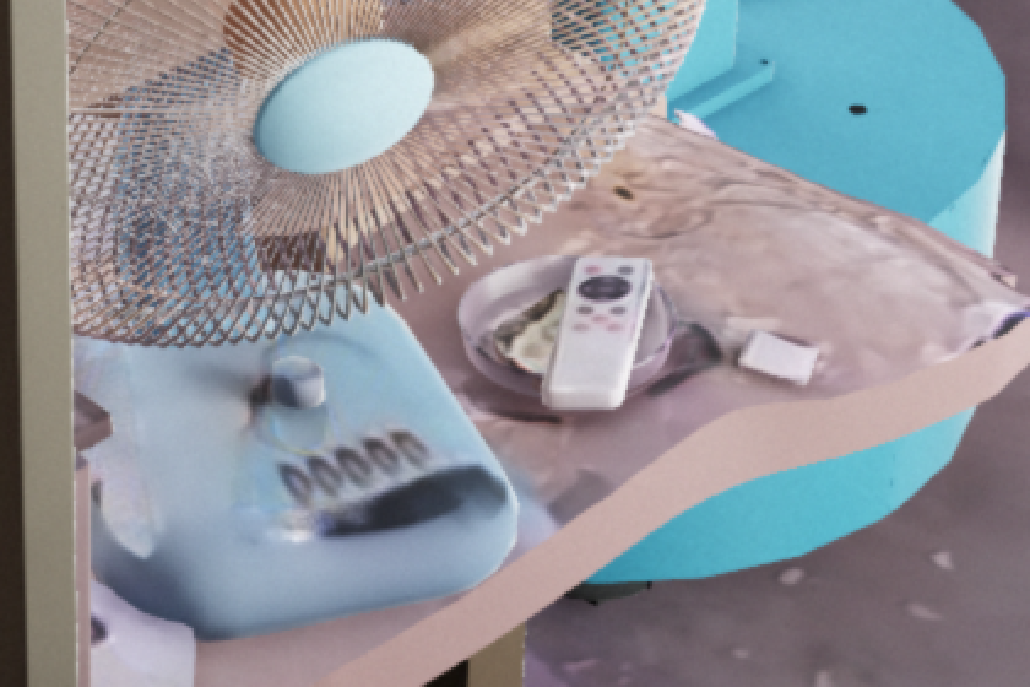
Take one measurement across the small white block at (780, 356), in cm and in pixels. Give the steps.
True span ~ 4.0 cm
Edge pixels: (743, 347), (813, 365)
Span in pixels = sqrt((813 - 743)**2 + (365 - 347)**2) = 72 px
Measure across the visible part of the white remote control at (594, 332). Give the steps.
True span ~ 4.6 cm
Edge pixels: (559, 323), (637, 343)
Span in pixels = sqrt((637 - 559)**2 + (343 - 323)**2) = 81 px
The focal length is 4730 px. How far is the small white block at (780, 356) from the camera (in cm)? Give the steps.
Depth = focal length * true span / span in pixels = 4730 * 4.0 / 72 = 262.8 cm
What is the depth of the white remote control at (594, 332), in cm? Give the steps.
Depth = focal length * true span / span in pixels = 4730 * 4.6 / 81 = 268.6 cm
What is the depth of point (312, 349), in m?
2.539
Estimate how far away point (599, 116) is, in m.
2.367
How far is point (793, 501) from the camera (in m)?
3.124
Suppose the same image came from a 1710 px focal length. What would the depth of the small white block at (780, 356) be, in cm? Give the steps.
Depth = focal length * true span / span in pixels = 1710 * 4.0 / 72 = 95.0 cm
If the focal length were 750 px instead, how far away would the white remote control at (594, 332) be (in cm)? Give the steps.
Depth = focal length * true span / span in pixels = 750 * 4.6 / 81 = 42.6 cm
